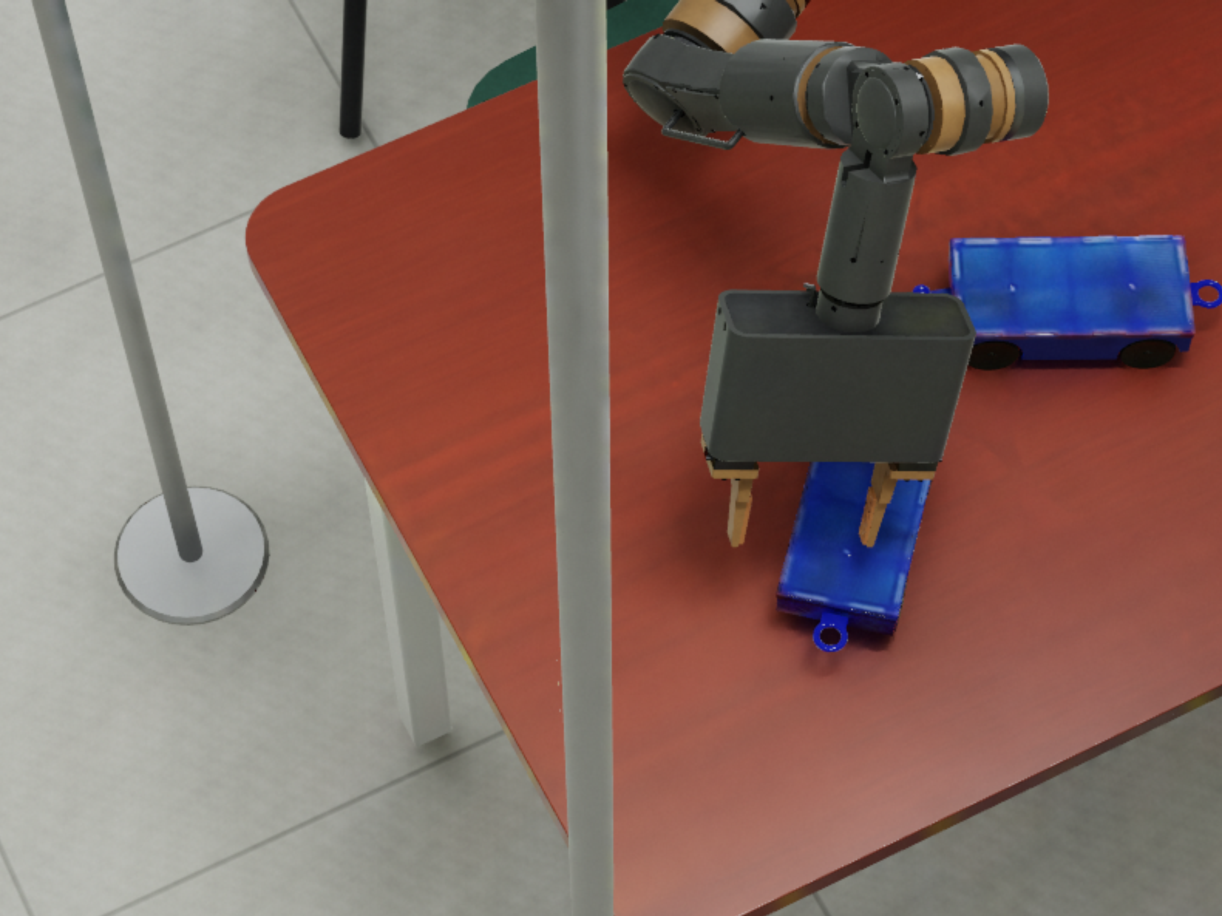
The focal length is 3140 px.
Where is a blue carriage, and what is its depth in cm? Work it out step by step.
Pixel: (1100, 286)
Edge pixels: (1068, 236), (1069, 359)
Size in pixels = √((1069 − 1068)² + (359 − 236)²) = 123 px
Actual size ≈ 8.0 cm
Depth = focal length × actual size / size in pixels = 3140 × 8.0 / 123 = 204.2 cm
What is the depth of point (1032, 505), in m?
1.962
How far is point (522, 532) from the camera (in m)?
1.970
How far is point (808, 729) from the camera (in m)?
1.898
